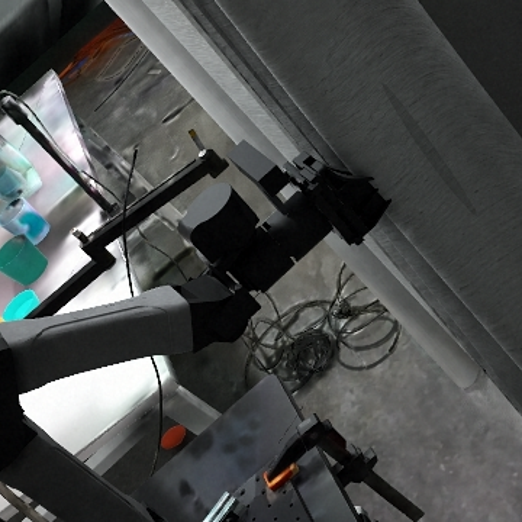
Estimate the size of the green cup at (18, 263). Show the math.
True span ≈ 10.4 cm
Opposite edges: (7, 275), (36, 246)
Span in pixels = √((36 - 7)² + (275 - 246)²) = 41 px
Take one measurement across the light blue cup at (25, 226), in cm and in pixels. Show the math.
True span ≈ 14.1 cm
Opposite edges: (6, 207), (40, 241)
Span in pixels = √((40 - 6)² + (241 - 207)²) = 48 px
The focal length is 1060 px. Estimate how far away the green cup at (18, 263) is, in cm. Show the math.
Distance = focal length · true span / span in pixels = 1060 · 10.4 / 41 = 268.9 cm
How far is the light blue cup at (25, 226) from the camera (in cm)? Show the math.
Distance = focal length · true span / span in pixels = 1060 · 14.1 / 48 = 311.4 cm
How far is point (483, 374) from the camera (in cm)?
277.0
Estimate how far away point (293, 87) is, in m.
1.067
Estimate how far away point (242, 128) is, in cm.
215.6
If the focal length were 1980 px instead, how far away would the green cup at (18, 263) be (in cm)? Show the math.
Distance = focal length · true span / span in pixels = 1980 · 10.4 / 41 = 502.2 cm
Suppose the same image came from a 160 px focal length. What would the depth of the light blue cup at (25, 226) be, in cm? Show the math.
Distance = focal length · true span / span in pixels = 160 · 14.1 / 48 = 47.0 cm
